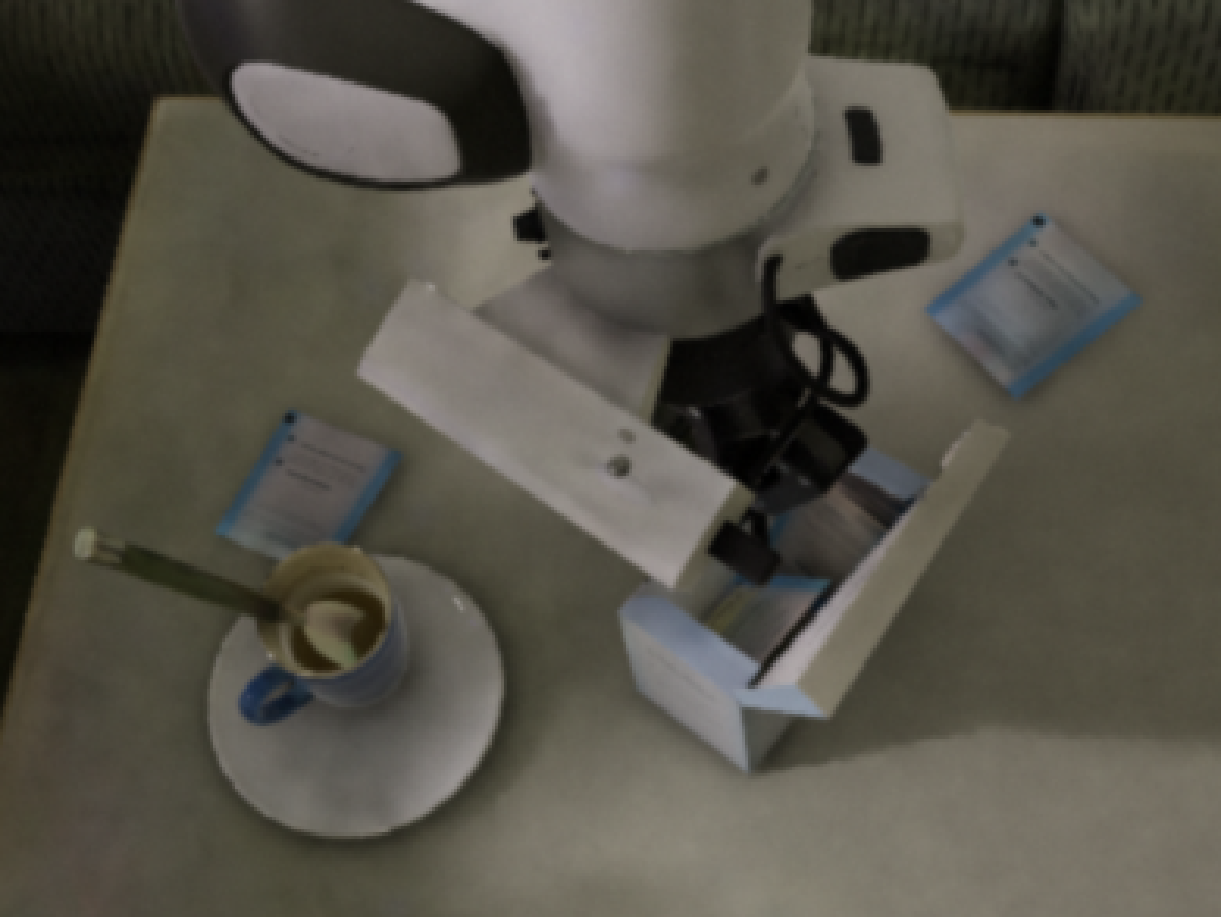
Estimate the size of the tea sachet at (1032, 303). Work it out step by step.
Physical span ~ 6.7 cm
Opposite edges: (991, 253), (1074, 353)
Span in pixels = sqrt((1074 - 991)**2 + (353 - 253)**2) = 130 px
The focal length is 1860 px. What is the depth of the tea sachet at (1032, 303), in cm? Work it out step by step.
Distance from the camera = focal length * physical span / span in pixels = 1860 * 6.7 / 130 = 95.9 cm
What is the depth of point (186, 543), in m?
0.933
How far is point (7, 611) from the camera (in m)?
1.469
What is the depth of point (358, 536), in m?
0.919
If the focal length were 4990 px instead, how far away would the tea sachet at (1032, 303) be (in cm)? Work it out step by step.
Distance from the camera = focal length * physical span / span in pixels = 4990 * 6.7 / 130 = 257.2 cm
